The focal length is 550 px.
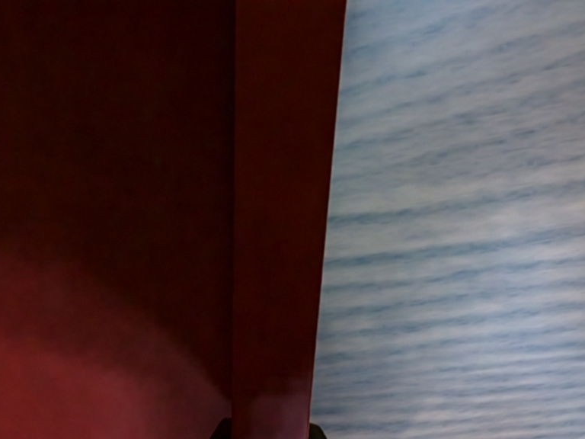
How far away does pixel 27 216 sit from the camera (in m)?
0.084

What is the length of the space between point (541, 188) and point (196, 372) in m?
0.072

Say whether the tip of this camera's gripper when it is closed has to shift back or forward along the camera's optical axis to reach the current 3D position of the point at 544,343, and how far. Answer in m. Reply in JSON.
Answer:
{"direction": "forward", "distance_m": 0.027}

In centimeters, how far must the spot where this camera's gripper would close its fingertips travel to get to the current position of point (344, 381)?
3.4

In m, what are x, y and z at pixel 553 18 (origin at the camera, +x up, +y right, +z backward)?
(0.033, 0.043, -0.092)

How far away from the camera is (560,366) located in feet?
0.405

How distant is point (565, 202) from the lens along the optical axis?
106mm

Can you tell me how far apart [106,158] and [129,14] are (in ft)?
0.069

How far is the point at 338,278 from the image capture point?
11.1 cm

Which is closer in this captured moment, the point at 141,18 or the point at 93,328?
the point at 141,18

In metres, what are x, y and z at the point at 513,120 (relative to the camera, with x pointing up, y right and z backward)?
(0.017, 0.039, -0.099)

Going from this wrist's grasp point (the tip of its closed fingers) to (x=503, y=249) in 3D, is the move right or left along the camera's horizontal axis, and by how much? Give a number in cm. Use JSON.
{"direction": "right", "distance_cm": 4.6}

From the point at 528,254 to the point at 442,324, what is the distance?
0.073ft

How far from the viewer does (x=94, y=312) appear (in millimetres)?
92

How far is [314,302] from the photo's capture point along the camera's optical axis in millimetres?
50

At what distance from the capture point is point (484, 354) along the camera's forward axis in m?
0.121

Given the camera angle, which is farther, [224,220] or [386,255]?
[386,255]

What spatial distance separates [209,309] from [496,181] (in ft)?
0.190

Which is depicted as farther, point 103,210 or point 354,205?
point 354,205

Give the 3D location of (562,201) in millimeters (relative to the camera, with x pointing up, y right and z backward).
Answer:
(3, 51, -106)

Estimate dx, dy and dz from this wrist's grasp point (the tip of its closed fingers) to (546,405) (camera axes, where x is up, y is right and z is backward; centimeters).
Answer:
(-0.1, 6.2, -3.5)

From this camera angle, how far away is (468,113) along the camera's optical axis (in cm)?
9.8

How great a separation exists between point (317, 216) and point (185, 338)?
0.056 metres

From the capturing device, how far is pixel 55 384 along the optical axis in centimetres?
9.8

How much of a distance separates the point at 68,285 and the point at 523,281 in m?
0.088
